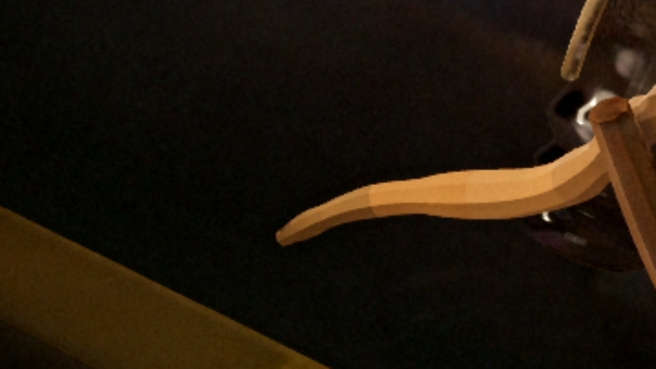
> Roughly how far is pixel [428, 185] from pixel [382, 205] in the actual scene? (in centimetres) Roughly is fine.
2 cm.
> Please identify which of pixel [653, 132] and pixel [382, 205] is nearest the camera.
Pixel [653, 132].
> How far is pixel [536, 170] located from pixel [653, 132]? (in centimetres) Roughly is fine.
7 cm.
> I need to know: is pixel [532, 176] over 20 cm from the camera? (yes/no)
Yes.
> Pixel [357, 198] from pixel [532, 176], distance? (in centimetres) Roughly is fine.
7 cm.
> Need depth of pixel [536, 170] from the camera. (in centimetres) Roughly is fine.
38 cm.
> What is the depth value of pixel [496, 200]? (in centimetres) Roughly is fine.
39 cm.
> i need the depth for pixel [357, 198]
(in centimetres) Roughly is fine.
42 cm.
